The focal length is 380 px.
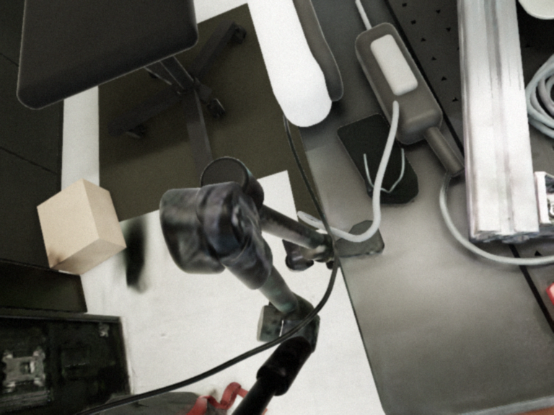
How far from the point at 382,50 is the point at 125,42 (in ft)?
2.401

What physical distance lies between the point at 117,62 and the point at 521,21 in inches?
32.43

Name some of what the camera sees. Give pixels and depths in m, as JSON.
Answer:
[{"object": "grey controller", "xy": [415, 94], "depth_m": 0.339}, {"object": "small carton", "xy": [89, 223], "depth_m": 1.187}, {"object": "chair", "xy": [110, 29], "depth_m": 0.911}]

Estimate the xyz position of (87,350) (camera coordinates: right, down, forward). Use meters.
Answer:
(-0.507, 0.383, 1.014)

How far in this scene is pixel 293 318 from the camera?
28.6cm

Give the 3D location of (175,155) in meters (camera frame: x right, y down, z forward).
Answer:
(-0.358, -0.185, 1.338)

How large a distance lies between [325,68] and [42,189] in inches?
52.29

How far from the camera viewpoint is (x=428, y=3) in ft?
1.284

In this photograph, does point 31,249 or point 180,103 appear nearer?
point 31,249

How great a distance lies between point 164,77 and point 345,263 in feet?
3.879

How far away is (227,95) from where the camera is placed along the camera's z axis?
4.437 ft

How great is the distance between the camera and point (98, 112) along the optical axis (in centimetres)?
152.1

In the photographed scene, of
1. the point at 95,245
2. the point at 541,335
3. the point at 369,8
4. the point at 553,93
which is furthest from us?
the point at 95,245

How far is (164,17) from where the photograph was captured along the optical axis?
86.8cm

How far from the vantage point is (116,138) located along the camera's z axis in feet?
4.745

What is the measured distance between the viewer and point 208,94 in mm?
1275

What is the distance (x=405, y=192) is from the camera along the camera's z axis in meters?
0.342

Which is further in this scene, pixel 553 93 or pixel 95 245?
pixel 95 245
